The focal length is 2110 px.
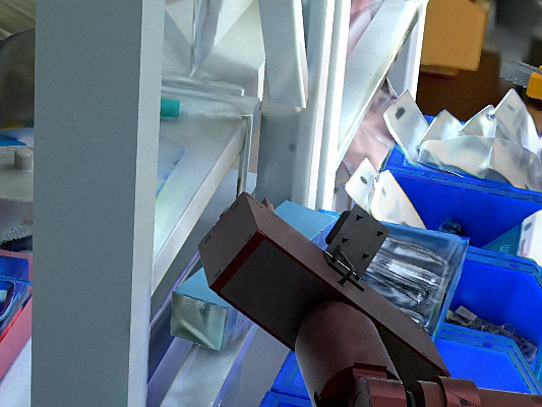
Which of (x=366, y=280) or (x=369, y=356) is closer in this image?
(x=369, y=356)

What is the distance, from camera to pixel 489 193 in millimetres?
1666

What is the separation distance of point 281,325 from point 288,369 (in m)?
0.243

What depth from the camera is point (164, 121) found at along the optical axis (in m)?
1.452

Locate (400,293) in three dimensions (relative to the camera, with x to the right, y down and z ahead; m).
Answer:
(0.089, 0.062, 1.444)

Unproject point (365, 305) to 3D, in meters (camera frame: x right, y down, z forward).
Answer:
(0.053, 0.057, 1.174)

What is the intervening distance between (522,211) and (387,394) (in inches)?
26.57

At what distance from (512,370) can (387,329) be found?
306 millimetres

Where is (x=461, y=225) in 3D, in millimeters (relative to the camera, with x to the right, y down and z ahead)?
(152, 17, 1682)

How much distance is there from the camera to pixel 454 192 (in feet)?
5.484

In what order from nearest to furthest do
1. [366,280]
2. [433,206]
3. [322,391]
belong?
[322,391]
[366,280]
[433,206]

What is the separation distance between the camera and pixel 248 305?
1.151 metres

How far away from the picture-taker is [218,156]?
1408mm

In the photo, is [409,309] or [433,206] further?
[433,206]

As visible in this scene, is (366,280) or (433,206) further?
(433,206)

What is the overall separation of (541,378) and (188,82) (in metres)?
0.329

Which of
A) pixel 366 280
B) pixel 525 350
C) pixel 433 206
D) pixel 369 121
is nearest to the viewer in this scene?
pixel 366 280

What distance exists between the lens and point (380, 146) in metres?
1.749

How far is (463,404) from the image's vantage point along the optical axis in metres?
1.011

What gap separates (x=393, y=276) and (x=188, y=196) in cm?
18.8

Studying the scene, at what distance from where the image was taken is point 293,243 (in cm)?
117.6

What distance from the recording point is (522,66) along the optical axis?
1353 mm

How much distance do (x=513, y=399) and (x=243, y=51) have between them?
1.949 feet
